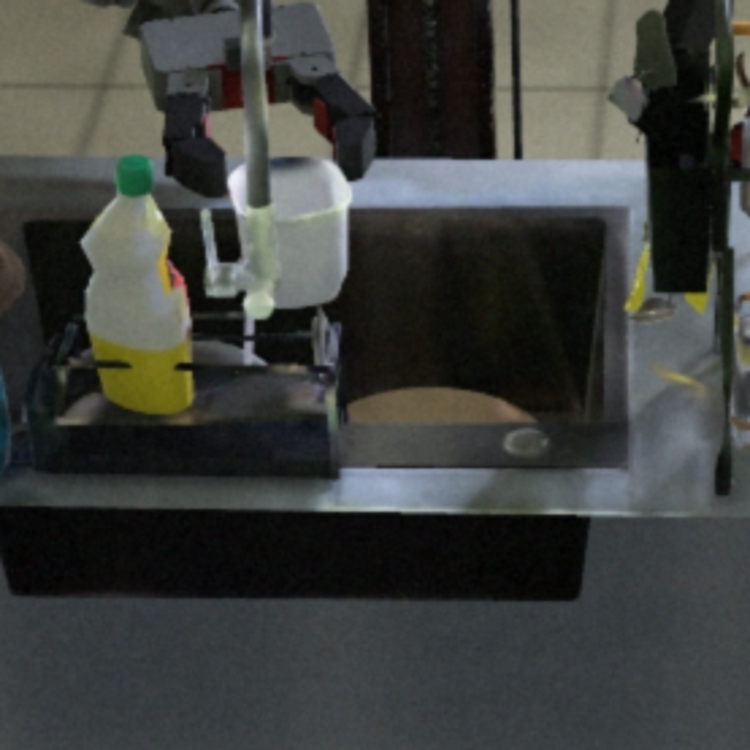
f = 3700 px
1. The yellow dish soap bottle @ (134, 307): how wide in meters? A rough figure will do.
0.1
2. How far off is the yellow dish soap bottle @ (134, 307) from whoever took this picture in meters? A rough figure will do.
3.2
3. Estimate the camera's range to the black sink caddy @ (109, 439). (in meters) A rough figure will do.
3.3
